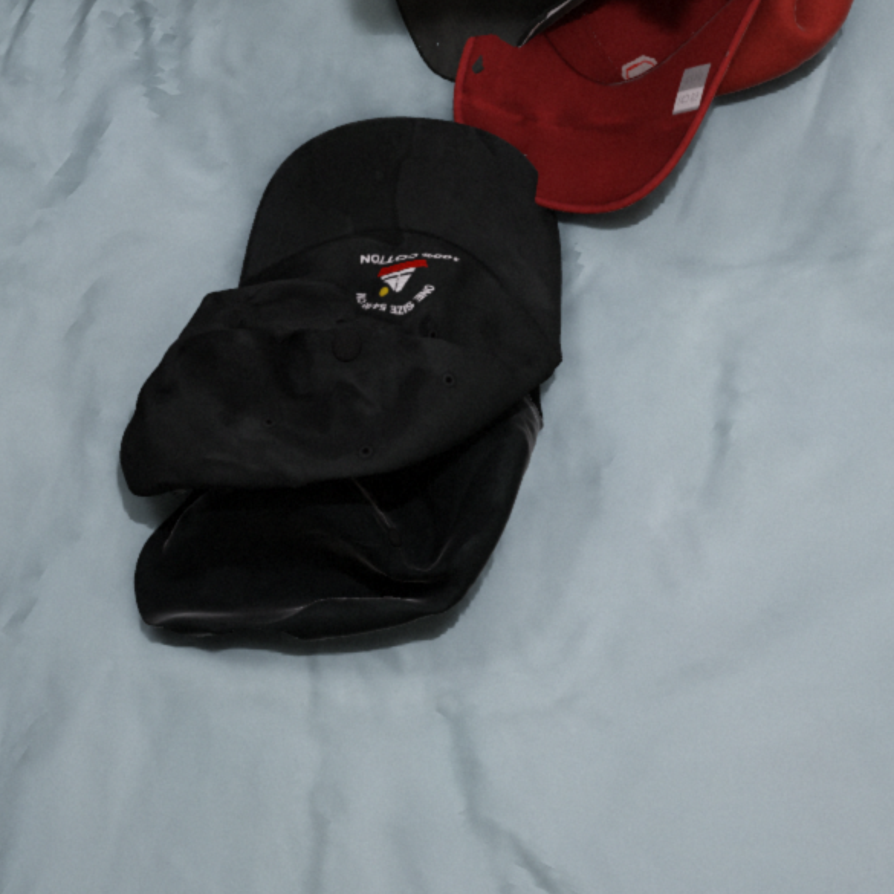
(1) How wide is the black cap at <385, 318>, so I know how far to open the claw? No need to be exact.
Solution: 0.2 m
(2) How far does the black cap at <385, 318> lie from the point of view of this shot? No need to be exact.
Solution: 2.4 m
